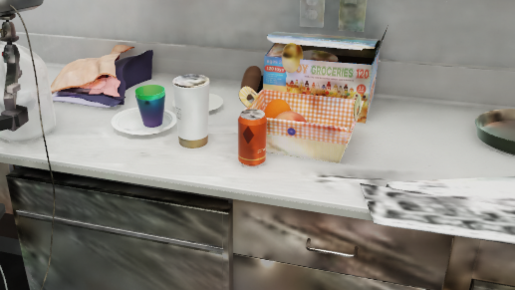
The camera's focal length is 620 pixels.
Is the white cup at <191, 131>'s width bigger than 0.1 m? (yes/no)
No.

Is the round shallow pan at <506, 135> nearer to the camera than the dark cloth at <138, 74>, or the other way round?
The round shallow pan.

